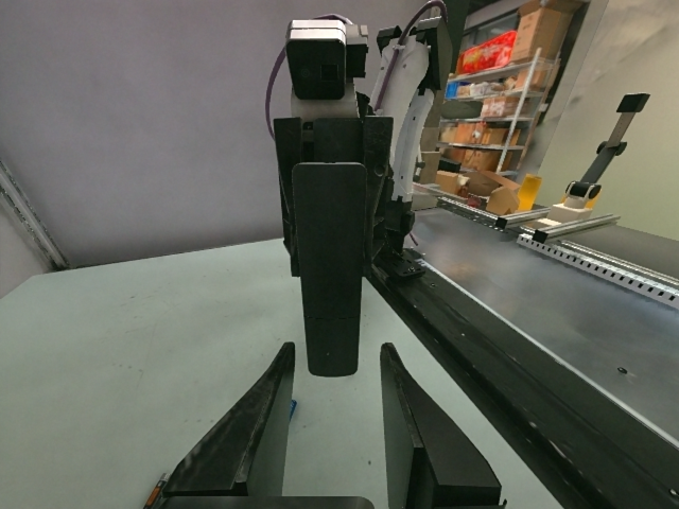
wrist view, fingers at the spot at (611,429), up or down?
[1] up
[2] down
2
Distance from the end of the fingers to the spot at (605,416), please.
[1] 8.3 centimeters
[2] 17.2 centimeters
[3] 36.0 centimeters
3
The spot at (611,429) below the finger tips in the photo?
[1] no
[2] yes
2
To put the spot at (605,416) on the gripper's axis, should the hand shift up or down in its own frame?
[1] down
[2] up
1
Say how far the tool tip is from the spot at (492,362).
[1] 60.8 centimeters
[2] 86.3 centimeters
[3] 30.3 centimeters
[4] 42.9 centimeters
3
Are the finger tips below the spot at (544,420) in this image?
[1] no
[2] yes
1
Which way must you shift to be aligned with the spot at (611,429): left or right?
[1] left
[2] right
2
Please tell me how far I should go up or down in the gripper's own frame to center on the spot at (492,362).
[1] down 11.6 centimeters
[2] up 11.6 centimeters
1
